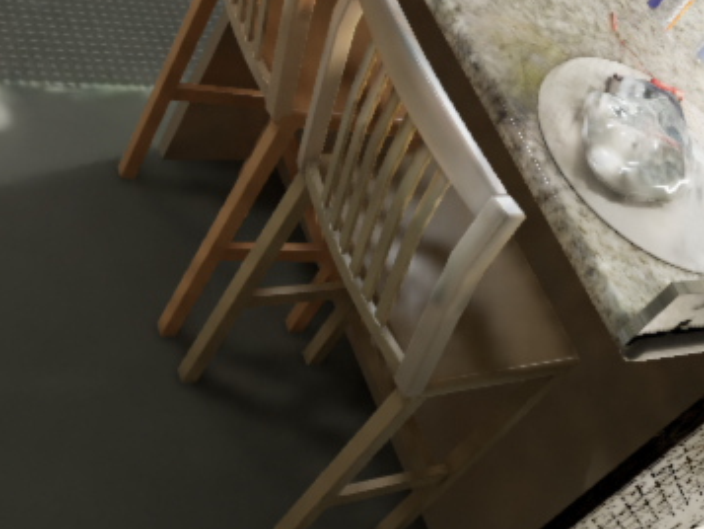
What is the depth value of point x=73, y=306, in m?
2.38
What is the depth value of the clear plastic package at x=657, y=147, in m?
1.67
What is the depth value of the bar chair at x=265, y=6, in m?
1.86
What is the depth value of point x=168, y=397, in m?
2.34
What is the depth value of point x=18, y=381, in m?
2.22
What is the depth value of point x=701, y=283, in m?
1.40
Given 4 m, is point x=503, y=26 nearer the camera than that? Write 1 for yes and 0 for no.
1
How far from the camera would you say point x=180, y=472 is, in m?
2.25
